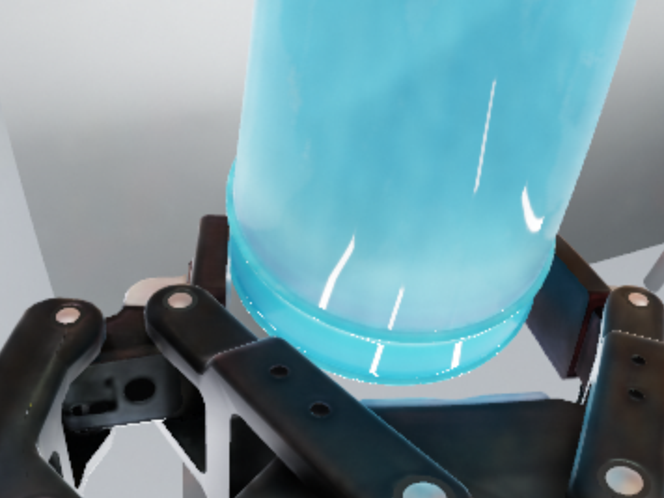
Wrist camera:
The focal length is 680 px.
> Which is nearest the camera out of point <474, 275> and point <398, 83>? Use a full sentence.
Between point <474, 275> and point <398, 83>, the one closer to the camera is point <398, 83>.
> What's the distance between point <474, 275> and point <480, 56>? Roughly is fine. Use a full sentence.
Measured point to point, point <474, 275> and point <480, 56> are 4 cm apart.
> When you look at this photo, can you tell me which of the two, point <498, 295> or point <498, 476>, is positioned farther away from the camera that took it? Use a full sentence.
Looking at point <498, 295> and point <498, 476>, the one further back is point <498, 295>.
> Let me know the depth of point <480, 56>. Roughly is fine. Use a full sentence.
Relative to the camera, point <480, 56> sits at a depth of 8 cm.
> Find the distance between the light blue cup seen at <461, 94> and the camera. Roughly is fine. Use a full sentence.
The range from the camera to the light blue cup seen at <461, 94> is 9 cm.
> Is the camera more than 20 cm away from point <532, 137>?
No
